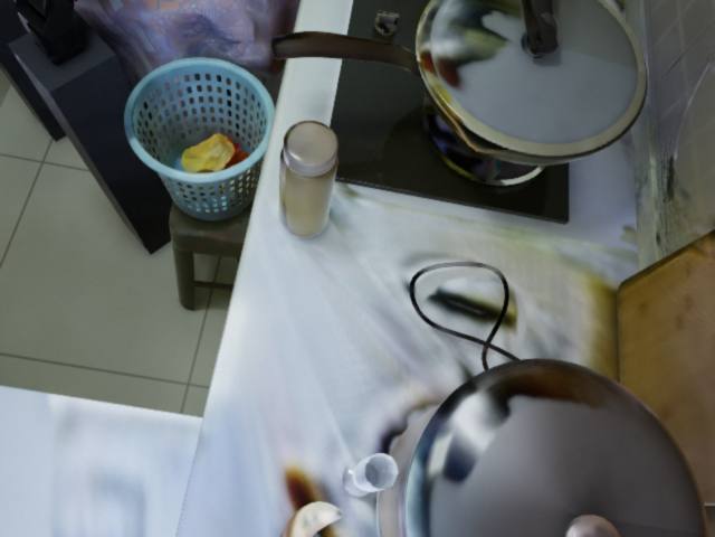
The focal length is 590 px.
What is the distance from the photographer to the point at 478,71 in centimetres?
79.2

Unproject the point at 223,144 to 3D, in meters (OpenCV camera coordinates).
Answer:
(-0.298, -0.276, 1.311)

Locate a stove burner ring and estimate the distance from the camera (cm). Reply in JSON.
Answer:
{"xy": [463, 159], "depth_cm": 94.3}

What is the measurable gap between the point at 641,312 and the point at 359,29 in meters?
0.651

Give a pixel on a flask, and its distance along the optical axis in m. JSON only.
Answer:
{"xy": [306, 214], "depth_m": 0.803}

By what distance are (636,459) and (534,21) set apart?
550mm

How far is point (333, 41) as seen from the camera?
0.774 m

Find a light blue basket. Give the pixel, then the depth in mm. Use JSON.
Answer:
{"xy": [167, 170], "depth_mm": 1078}

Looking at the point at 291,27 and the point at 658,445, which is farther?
the point at 291,27

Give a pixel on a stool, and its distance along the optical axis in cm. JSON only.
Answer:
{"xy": [199, 232], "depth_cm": 132.0}

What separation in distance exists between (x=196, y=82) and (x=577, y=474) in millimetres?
1038

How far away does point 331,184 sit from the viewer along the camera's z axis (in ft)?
2.493

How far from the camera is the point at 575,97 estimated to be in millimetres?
790

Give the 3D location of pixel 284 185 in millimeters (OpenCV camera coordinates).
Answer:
(-95, -108, 761)

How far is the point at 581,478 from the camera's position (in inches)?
21.49

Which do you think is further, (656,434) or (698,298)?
(698,298)

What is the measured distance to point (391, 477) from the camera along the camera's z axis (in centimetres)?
63.0

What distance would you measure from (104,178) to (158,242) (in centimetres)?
40.9

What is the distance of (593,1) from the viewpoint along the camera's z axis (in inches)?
34.16

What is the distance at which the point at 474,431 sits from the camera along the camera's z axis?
1.825 ft
